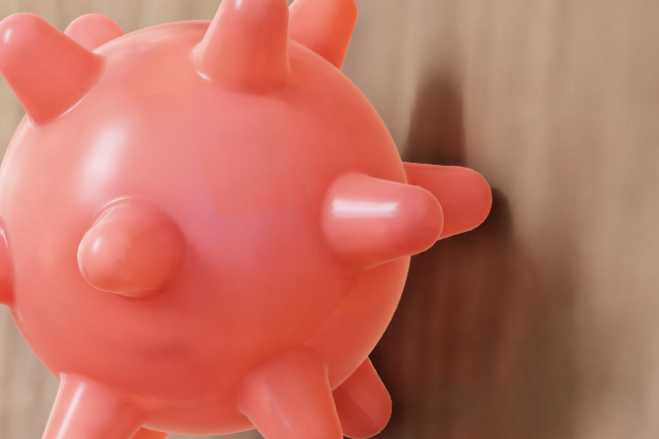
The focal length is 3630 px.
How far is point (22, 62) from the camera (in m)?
0.428
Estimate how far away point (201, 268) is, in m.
0.418
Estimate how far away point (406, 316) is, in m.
0.459
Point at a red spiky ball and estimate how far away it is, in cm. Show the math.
Pixel: (160, 182)
Edges: (183, 20), (212, 434)
Size in pixels = sqrt((212 - 183)**2 + (434 - 20)**2) = 415 px
Physical size ~ 4.9 cm
Distance from the camera = focal length * physical size / size in pixels = 3630 * 4.9 / 415 = 42.9 cm
